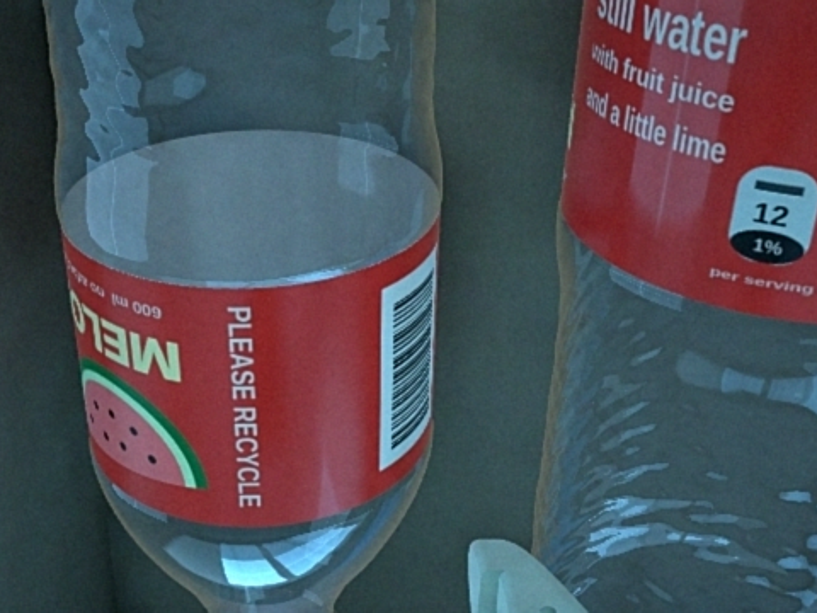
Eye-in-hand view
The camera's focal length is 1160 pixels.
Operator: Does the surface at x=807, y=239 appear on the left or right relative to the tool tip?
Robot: right
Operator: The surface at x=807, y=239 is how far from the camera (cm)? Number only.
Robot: 14.4
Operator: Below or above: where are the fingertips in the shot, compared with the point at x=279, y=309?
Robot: Below.
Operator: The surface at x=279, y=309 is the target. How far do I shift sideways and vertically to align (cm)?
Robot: left 0.7, then up 0.6
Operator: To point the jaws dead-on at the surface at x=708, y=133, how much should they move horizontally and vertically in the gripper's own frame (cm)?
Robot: right 4.7, then up 3.9
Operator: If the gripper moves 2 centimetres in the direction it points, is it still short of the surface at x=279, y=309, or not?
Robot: Yes.
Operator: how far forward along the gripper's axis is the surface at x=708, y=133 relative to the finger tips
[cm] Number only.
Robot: 3.1
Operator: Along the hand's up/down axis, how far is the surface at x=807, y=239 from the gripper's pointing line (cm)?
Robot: up 2.7
